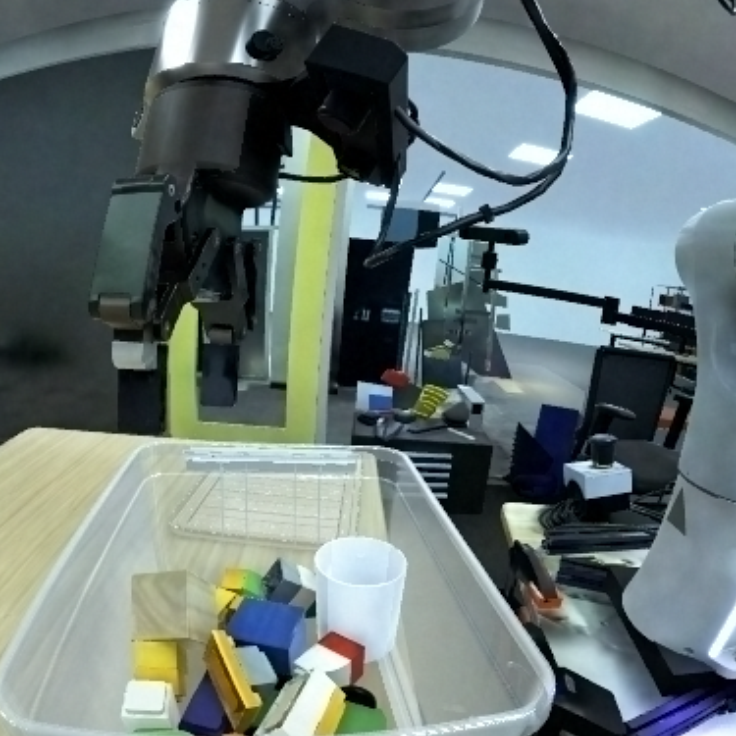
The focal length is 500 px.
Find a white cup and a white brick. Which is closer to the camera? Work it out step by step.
White cup: pixel (362, 589), depth ≈ 34.4 cm
White brick: pixel (136, 709), depth ≈ 23.3 cm
Compare the depths: 23.3 < 34.4
Answer: white brick
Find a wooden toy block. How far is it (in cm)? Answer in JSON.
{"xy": [183, 607], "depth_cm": 29.8}
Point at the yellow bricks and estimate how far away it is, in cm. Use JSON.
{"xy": [150, 668], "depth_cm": 27.6}
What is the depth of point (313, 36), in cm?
19.6
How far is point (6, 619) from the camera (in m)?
0.309
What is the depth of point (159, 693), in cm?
25.1
